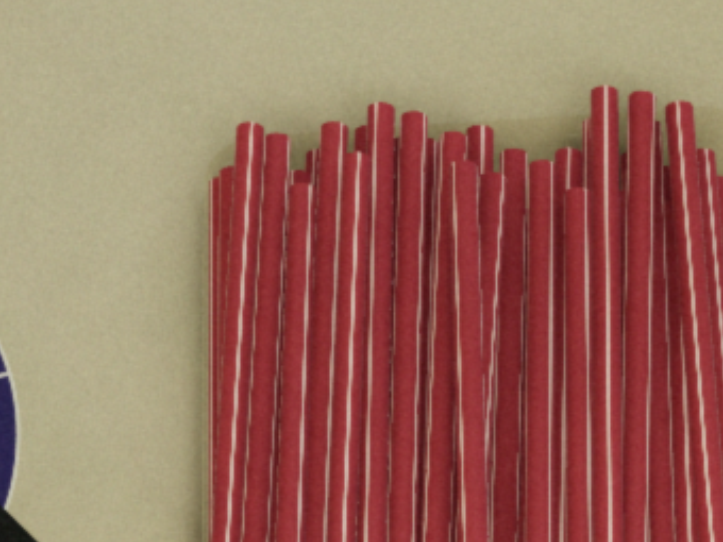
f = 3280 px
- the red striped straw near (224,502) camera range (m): 0.692
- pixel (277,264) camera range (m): 0.720
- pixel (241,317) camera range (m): 0.713
